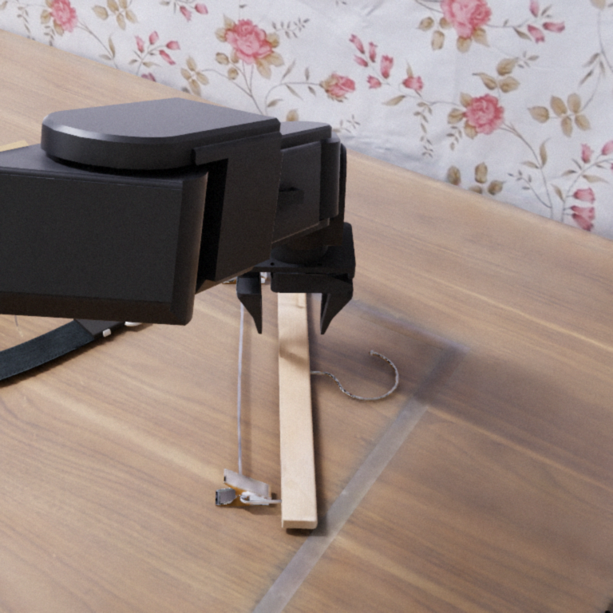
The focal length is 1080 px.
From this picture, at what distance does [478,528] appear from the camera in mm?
878

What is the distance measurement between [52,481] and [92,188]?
0.42 m

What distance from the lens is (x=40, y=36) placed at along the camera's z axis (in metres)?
1.50

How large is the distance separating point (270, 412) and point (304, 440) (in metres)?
0.06

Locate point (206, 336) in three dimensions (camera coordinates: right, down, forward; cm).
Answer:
(-9.7, 2.9, 104.5)

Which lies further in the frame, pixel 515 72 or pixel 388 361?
pixel 515 72

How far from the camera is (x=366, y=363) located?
102.4cm

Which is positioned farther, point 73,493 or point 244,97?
point 244,97

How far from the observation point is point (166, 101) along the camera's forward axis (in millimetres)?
682

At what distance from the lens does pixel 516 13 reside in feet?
3.75

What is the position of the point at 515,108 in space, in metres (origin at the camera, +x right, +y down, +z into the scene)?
(0.232, -0.220, 1.203)

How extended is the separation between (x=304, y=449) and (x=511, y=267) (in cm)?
35.6

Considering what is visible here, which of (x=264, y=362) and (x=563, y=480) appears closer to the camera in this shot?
(x=563, y=480)

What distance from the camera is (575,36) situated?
112.5 centimetres

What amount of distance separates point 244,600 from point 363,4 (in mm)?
704

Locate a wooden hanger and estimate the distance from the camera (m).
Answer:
(302,483), 0.888 m

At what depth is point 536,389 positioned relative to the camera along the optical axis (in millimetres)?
1006

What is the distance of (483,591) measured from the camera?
83.2cm
